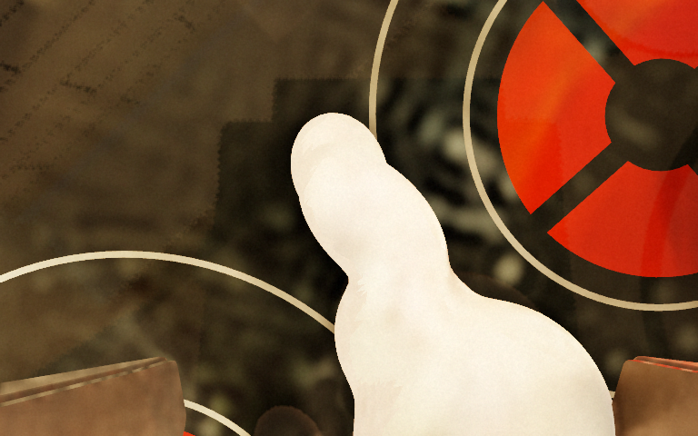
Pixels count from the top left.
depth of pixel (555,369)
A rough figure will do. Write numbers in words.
Ten centimetres
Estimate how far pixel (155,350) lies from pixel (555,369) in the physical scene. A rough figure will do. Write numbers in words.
Six centimetres
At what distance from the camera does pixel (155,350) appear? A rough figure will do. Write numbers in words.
Thirteen centimetres
